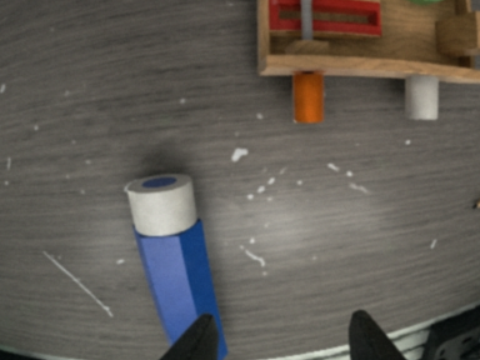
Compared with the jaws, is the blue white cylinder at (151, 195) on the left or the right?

Horizontally, the blue white cylinder at (151, 195) is offset from the gripper to the left.

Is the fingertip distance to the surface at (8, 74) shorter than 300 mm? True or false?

True

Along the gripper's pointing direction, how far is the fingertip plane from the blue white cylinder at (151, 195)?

Looking down the gripper's axis, the fingertips are behind the blue white cylinder at (151, 195) by 6.9 cm.

